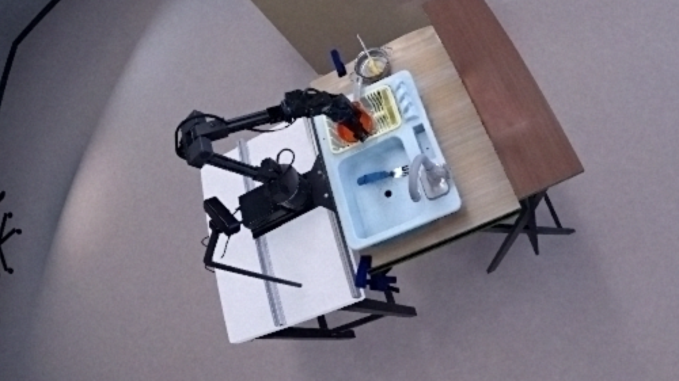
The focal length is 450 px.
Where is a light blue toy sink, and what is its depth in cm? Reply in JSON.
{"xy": [413, 194], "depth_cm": 83.3}
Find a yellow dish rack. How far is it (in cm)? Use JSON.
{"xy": [393, 113], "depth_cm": 108.7}
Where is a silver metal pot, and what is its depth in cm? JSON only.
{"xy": [363, 67], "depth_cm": 123.3}
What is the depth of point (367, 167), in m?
1.094
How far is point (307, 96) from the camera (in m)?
0.845
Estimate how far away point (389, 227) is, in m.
1.026
